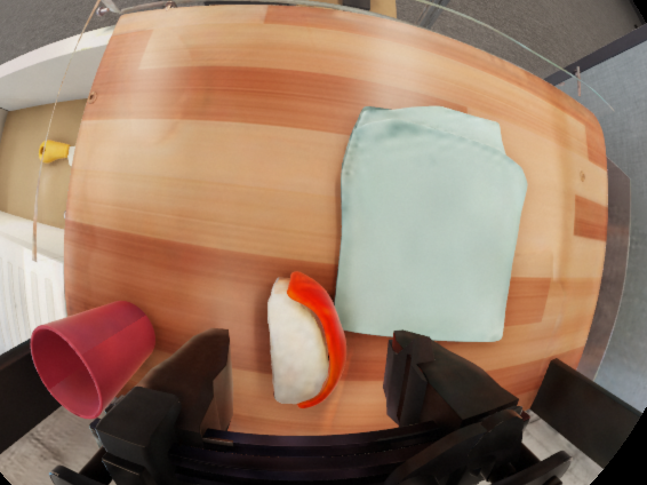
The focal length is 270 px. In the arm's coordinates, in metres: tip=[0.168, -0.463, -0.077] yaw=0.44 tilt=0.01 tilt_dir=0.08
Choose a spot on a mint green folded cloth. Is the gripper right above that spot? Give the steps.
Mint green folded cloth: at (431, 189)
Spot straight below the gripper: (310, 356)
Offset right in the image ≈ 0.056 m
Offset up in the image ≈ 0.064 m
Image right, in the arm's axes = (cos(yaw), sin(yaw)) = (cos(0.44), sin(0.44)) = (0.905, 0.426)
Image up, in the arm's axes = (-sin(yaw), cos(yaw)) = (-0.426, 0.905)
Move = offset right × image right + offset up × image up = 0.056 × (0.905, 0.426) + 0.064 × (-0.426, 0.905) = (0.023, 0.082) m
Goal = tip + move = (0.168, -0.463) + (0.023, 0.082) = (0.191, -0.381) m
Distance to move = √(0.023² + 0.082²) = 0.085 m
Lined up (within 0.02 m)? 0.085 ≥ 0.02, so no
